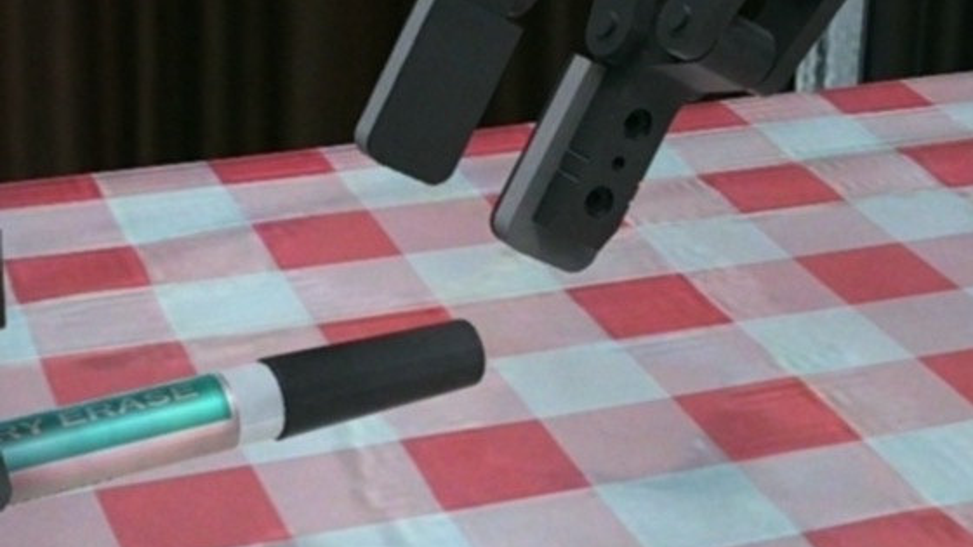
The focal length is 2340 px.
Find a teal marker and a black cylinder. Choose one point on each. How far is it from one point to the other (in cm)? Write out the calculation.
Teal marker: at (99, 424), depth ≈ 42.1 cm
Black cylinder: at (310, 375), depth ≈ 44.4 cm
Offset across the image ≈ 3.5 cm
Depth offset = 44.4 − 42.1 = 2.3 cm
Total distance = √(offset across the image² + depth offset²) = √(3.5² + 2.3²) = 4.2 cm
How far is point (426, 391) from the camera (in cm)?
46.0
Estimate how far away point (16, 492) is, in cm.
41.3
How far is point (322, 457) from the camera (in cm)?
62.0
